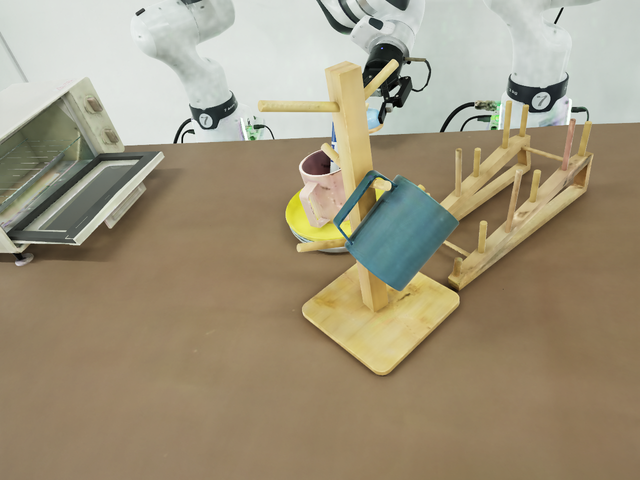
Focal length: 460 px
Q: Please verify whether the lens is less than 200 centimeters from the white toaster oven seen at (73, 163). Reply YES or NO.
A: YES
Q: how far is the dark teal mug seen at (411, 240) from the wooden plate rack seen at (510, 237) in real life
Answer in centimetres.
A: approximately 26.0 centimeters
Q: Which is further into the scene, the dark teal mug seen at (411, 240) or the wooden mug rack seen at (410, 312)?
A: the wooden mug rack
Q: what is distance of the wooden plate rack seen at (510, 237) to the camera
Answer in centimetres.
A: approximately 65.2 centimeters
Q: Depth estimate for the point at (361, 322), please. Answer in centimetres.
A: approximately 61.1 centimeters
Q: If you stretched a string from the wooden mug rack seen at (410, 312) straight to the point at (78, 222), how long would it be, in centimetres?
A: approximately 59.3 centimeters
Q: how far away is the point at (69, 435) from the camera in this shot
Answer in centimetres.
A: approximately 57.0 centimeters
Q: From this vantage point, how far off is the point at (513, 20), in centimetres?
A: approximately 90.9 centimeters
